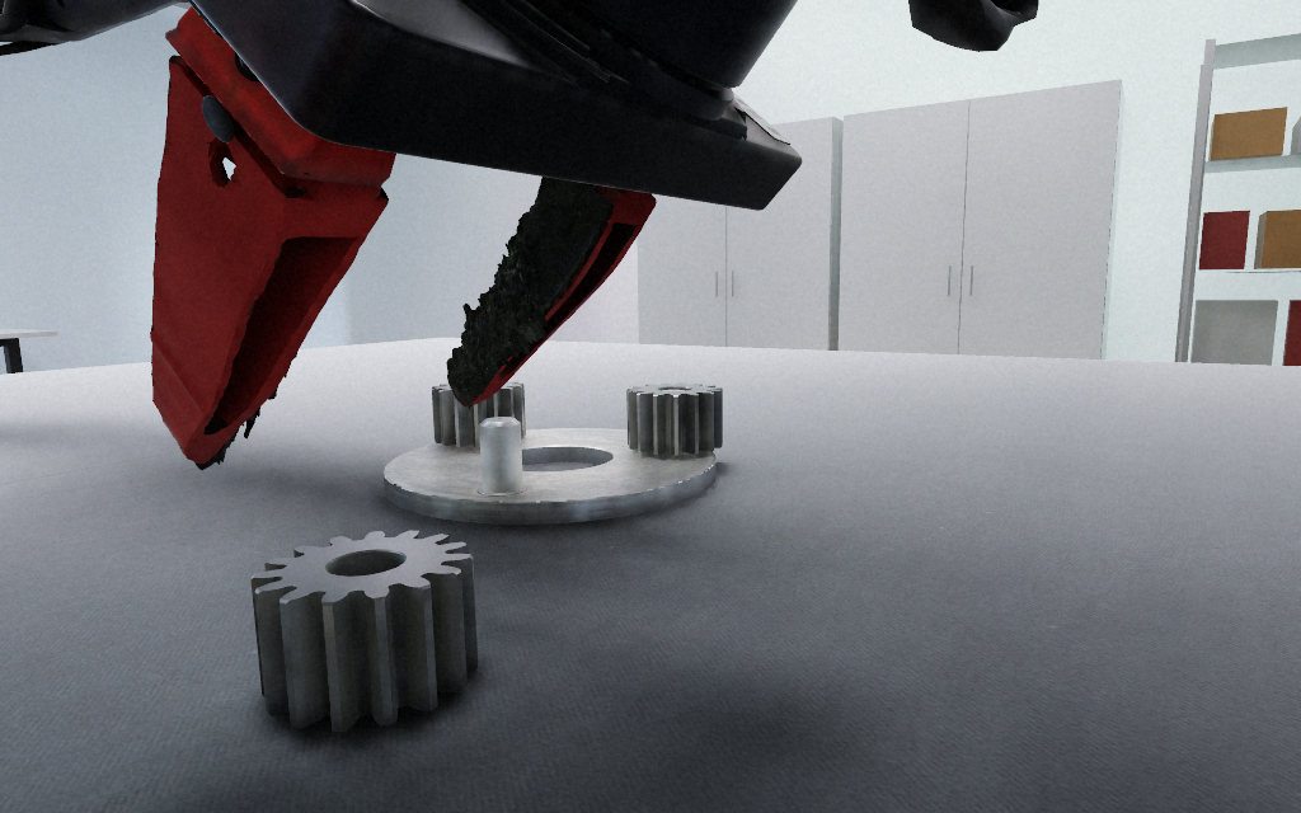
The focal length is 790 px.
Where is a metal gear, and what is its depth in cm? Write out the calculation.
Position in the image: (660, 423)
Opposite edges: (627, 418), (722, 418)
Span in the image = 722 - 627 = 95 px
Physical span ≈ 4.1 cm
Depth = focal length · physical span / span in the image = 790 · 4.1 / 95 = 34.1 cm
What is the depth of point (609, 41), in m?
0.098
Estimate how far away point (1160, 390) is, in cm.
56.1
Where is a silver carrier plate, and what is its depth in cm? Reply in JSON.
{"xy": [529, 499], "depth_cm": 26.9}
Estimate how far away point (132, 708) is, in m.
0.154
